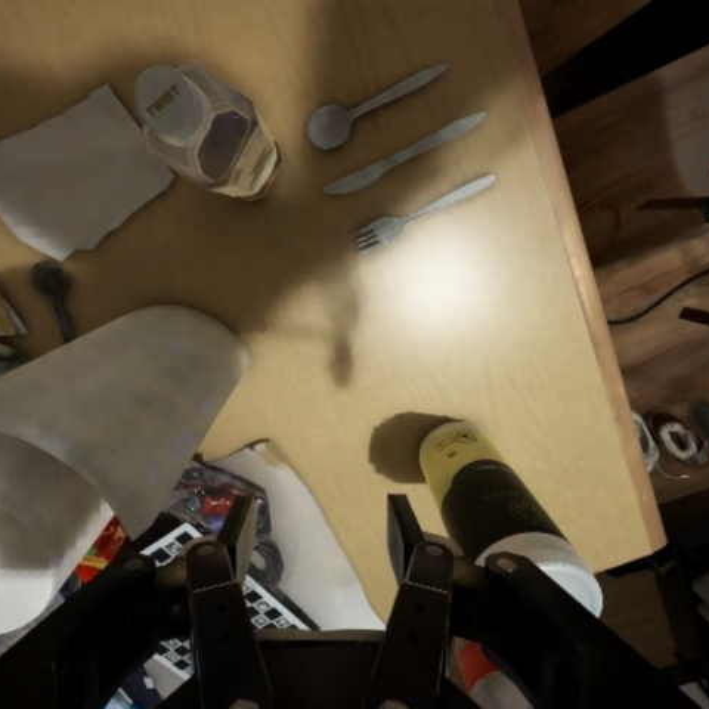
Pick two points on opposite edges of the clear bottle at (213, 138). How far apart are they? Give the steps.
Actual size ≈ 5.8 cm
Endpoints: (188, 178), (242, 93)
Apparent size = √((242 − 188)² + (178 − 93)²) = 101 px
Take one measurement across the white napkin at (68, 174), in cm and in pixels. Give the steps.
Actual size ≈ 16.8 cm
Endpoints: (4, 221), (137, 125)
Apparent size = √((137 − 4)² + (221 − 125)²) = 164 px
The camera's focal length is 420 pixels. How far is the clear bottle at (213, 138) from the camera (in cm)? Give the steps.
Depth = focal length × actual size ÷ apparent size = 420 × 5.8 ÷ 101 = 24.1 cm
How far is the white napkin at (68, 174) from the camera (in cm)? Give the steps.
Depth = focal length × actual size ÷ apparent size = 420 × 16.8 ÷ 164 = 43.0 cm
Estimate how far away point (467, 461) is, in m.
0.40
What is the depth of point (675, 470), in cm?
136.5
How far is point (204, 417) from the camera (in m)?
0.31
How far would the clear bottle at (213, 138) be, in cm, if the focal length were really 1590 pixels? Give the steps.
Depth = focal length × actual size ÷ apparent size = 1590 × 5.8 ÷ 101 = 91.3 cm
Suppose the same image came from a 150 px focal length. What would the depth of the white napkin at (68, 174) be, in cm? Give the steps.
Depth = focal length × actual size ÷ apparent size = 150 × 16.8 ÷ 164 = 15.4 cm
